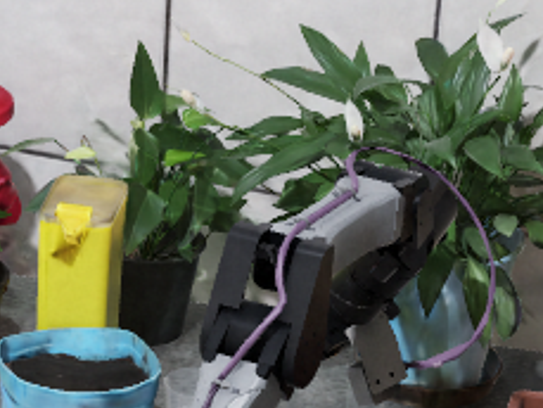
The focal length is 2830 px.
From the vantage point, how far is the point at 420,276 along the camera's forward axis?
2819mm

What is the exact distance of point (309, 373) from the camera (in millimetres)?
2425

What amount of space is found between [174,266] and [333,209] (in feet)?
2.032

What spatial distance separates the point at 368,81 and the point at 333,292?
316mm

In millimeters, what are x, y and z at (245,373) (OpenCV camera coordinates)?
(-22, 143, 2386)

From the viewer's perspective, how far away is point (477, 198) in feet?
9.736

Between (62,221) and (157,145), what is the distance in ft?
0.738

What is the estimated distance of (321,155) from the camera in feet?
9.457

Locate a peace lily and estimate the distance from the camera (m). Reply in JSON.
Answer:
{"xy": [442, 119], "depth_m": 2.957}

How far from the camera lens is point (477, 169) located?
115.04 inches

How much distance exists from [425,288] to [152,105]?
423 millimetres

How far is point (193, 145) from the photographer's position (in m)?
3.110

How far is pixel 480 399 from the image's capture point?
3.057 meters

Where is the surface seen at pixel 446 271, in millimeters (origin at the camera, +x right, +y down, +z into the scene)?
(176, 68, 2825)

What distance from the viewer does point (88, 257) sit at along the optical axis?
287.8 cm
